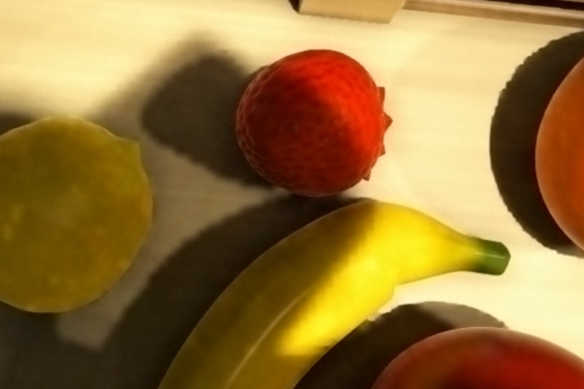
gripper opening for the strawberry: 4.4 cm
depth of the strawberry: 17.5 cm
